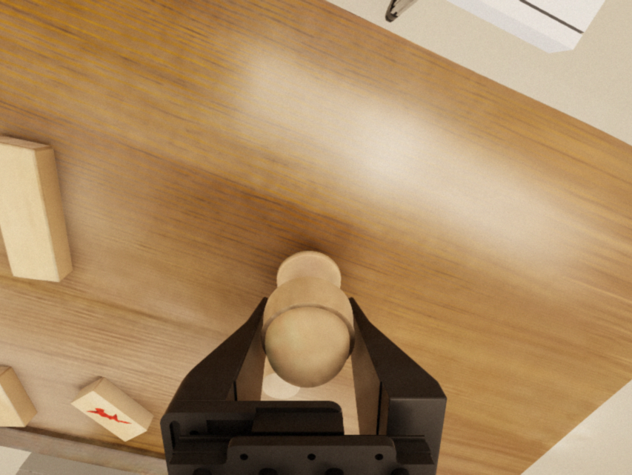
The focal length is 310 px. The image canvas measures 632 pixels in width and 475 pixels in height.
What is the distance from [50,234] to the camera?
7.62 inches

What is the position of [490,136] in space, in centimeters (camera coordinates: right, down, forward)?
(10.3, -6.0, 18.7)

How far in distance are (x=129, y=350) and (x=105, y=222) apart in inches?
4.59

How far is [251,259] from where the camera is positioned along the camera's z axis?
0.220 m

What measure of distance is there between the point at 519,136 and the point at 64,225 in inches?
11.60

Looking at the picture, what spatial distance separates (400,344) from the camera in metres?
0.258

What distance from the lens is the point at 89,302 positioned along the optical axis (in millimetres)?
234

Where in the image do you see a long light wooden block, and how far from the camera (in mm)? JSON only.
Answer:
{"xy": [25, 165], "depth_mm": 174}

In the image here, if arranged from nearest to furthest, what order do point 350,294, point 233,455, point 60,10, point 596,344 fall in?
point 233,455 → point 60,10 → point 350,294 → point 596,344

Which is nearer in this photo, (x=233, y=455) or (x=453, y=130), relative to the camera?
(x=233, y=455)

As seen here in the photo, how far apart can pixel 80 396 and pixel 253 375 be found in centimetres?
21.9

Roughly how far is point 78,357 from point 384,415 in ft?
0.885

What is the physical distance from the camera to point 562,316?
247 mm

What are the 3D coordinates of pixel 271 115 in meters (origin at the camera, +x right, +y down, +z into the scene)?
(-0.026, -0.071, 0.179)

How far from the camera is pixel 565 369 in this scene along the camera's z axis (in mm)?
273

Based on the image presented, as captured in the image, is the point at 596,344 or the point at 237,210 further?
the point at 596,344

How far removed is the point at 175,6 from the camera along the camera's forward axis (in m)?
0.156

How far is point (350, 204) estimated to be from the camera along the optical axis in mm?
204
